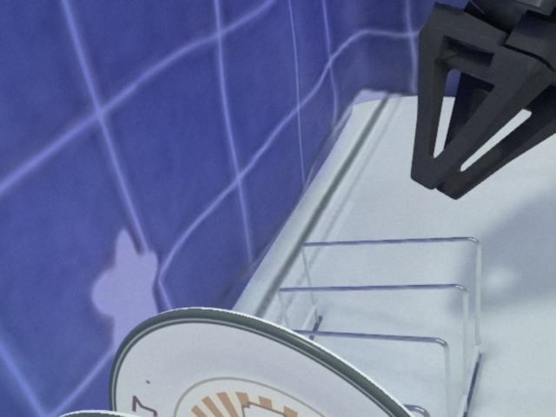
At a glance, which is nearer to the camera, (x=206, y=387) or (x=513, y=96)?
(x=206, y=387)

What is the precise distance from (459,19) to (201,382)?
205 mm

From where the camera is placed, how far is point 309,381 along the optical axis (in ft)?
0.65

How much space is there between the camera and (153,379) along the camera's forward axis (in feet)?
0.82

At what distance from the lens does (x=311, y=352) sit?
0.19 meters

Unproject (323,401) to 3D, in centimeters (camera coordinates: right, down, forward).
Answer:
(1.6, 6.6, 20.2)

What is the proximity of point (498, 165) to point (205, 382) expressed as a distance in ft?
0.61

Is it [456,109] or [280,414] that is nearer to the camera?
[280,414]

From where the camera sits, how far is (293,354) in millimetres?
195

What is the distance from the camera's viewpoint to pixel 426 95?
302 millimetres

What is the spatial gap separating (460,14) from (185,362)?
0.670ft

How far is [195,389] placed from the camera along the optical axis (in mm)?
244

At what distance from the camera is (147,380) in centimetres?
25.3

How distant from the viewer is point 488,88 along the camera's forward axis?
324 millimetres

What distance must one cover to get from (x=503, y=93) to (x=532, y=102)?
0.156ft

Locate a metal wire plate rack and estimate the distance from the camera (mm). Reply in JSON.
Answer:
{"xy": [468, 387], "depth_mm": 340}

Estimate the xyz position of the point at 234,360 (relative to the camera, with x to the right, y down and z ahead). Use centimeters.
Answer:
(-1.6, 5.6, 21.9)

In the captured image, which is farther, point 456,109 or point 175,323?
point 456,109
